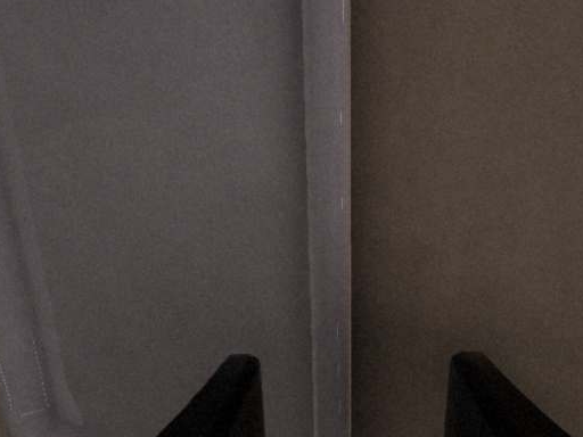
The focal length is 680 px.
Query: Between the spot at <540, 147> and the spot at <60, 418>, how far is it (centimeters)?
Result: Around 24.8 centimeters.
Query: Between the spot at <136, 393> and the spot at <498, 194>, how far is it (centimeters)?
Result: Around 16.5 centimeters.
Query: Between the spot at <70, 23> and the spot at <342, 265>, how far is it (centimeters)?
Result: Around 11.8 centimeters.
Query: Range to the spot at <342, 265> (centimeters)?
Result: Around 13.7 centimeters.
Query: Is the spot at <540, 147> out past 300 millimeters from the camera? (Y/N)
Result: N.
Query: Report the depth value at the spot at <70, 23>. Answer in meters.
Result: Around 0.203 meters.
